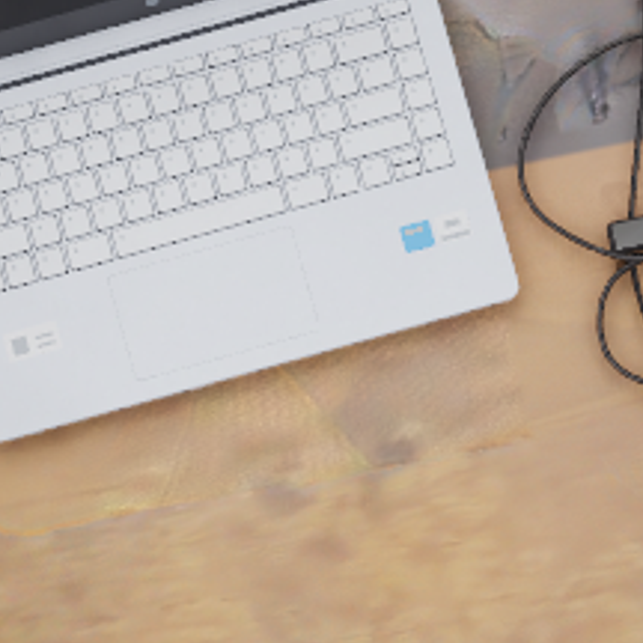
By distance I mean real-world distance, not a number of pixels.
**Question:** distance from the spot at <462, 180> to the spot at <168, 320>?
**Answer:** Close to 19 centimetres.

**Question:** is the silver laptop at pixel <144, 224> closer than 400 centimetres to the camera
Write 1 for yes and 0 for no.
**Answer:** 1

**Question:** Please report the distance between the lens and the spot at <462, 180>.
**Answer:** It's about 306 centimetres away.

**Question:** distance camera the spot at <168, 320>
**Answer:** It's 305 centimetres away.

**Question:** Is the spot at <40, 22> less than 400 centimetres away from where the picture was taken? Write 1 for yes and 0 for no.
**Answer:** 1

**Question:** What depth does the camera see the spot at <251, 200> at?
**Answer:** The spot at <251, 200> sits about 306 centimetres away.

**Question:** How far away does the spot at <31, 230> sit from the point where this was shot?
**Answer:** Looks like 306 centimetres.

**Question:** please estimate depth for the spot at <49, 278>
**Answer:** Around 306 centimetres.

